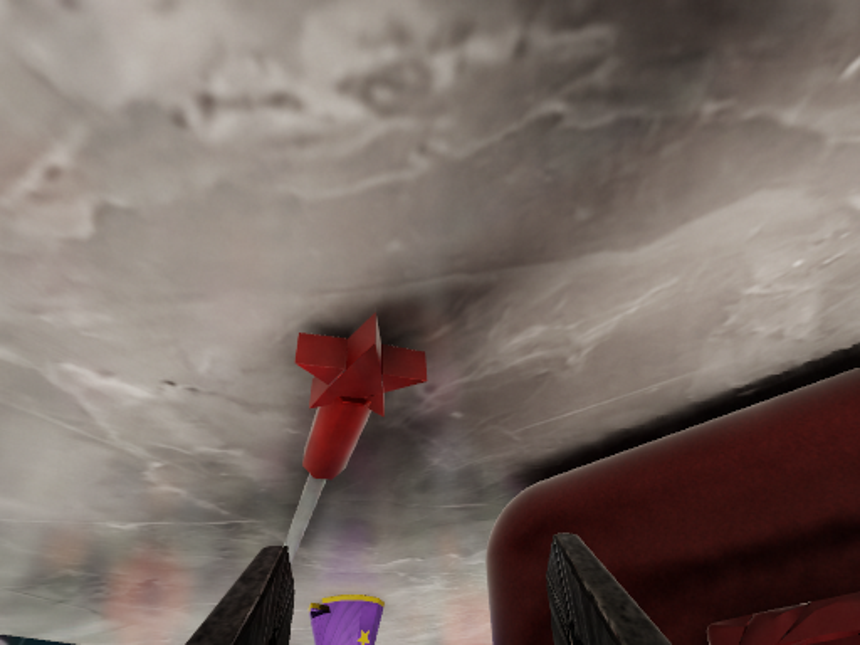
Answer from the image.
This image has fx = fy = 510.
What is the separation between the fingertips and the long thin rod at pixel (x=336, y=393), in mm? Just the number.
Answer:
51
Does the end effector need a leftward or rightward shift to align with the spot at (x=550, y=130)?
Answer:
right
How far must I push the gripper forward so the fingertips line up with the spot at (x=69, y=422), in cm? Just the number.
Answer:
6.4
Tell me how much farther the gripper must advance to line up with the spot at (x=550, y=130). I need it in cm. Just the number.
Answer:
3.9
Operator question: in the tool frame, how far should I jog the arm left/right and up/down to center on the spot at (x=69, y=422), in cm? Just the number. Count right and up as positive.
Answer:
(-10.8, -1.5)
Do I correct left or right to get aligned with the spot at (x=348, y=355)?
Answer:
left
